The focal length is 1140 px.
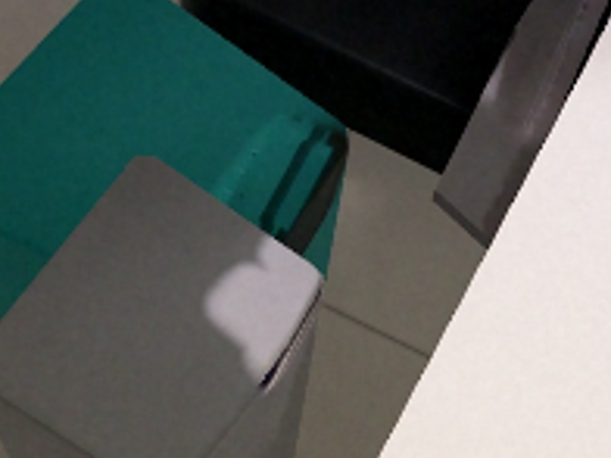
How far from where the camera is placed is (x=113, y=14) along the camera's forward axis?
48.85 inches

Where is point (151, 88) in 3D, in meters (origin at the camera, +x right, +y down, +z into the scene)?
(-0.153, -0.141, 1.197)

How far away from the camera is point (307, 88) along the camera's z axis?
1.44m

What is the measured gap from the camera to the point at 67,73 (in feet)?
3.93

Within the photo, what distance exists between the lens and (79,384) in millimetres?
789

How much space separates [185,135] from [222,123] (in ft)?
0.13

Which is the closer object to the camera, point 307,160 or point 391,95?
point 307,160

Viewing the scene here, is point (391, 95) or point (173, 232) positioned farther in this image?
point (391, 95)

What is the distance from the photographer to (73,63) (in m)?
1.21

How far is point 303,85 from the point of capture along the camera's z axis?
1.44 metres

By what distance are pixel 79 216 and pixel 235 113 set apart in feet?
0.63

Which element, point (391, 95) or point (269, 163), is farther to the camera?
point (391, 95)

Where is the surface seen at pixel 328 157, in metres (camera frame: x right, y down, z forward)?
(0.025, -0.073, 1.172)

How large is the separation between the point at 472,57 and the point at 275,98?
29.1 cm

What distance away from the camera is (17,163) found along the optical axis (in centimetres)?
114.1

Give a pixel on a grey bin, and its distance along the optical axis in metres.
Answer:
[144,347], 0.805 metres

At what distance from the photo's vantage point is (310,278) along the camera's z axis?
0.84 meters

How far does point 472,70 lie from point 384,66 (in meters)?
0.10
